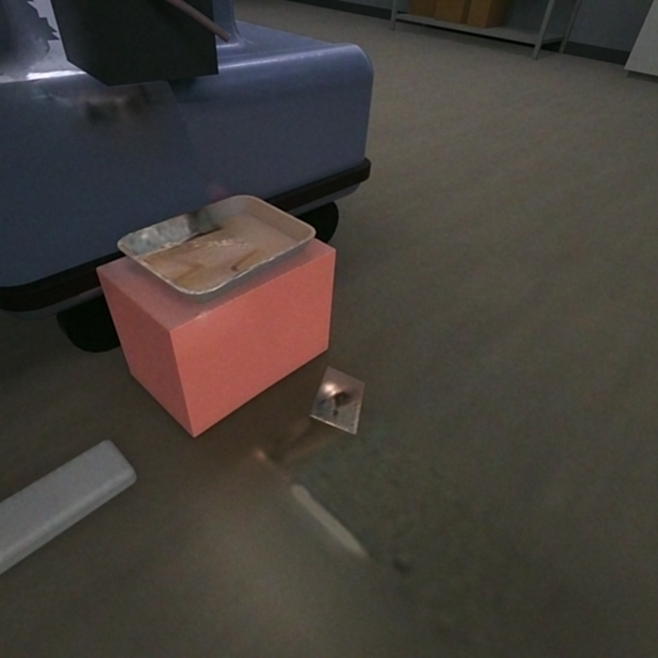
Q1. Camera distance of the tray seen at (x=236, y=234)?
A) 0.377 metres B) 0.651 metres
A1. B

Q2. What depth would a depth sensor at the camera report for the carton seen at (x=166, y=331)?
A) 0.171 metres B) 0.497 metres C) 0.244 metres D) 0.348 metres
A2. B

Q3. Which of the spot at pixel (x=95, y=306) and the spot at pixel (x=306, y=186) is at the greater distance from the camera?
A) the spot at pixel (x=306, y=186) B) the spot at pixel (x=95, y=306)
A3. A

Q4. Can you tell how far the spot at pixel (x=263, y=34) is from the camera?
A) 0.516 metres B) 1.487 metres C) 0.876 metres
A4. C

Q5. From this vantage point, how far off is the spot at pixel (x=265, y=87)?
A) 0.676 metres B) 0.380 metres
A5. A

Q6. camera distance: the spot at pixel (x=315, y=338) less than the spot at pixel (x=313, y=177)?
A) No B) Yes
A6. B

